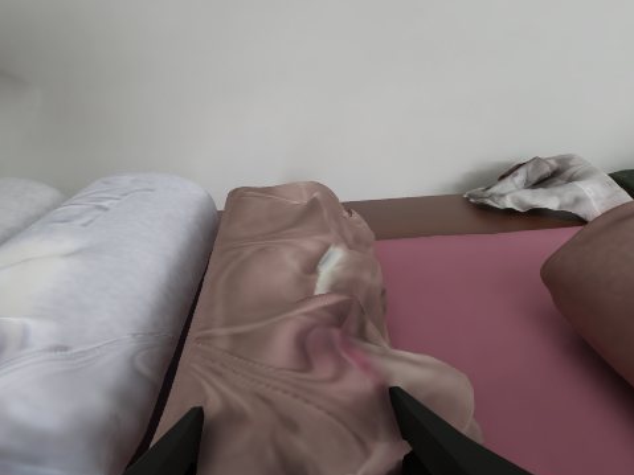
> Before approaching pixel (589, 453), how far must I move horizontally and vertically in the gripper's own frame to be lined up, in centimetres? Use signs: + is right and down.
(14.3, 6.6)
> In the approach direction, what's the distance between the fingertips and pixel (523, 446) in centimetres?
3.5
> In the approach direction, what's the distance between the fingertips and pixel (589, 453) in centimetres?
3.0
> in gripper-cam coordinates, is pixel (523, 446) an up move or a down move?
down
